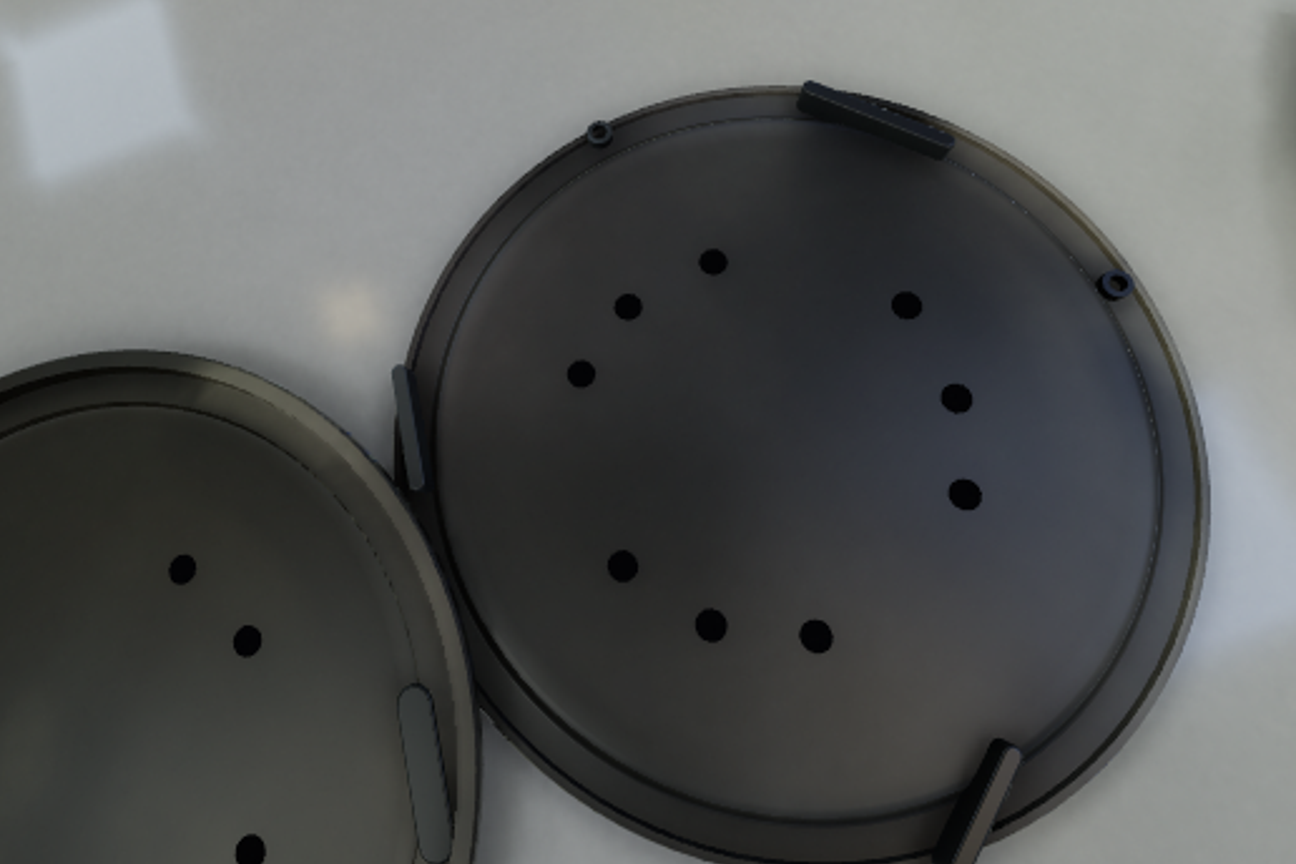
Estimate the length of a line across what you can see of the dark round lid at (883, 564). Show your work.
True size ≈ 20.4 cm
Edge pixels: (507, 188), (1094, 775)
Size in the image = sqrt((1094 - 507)^2 + (775 - 188)^2) = 830 px
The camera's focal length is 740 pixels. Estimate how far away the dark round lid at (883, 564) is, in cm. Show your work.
Distance = focal length * true size / size in the image = 740 * 20.4 / 830 = 18.2 cm
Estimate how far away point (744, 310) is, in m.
0.198
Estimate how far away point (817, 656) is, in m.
0.174
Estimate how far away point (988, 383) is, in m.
0.186
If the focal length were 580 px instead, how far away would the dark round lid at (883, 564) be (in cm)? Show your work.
Distance = focal length * true size / size in the image = 580 * 20.4 / 830 = 14.3 cm
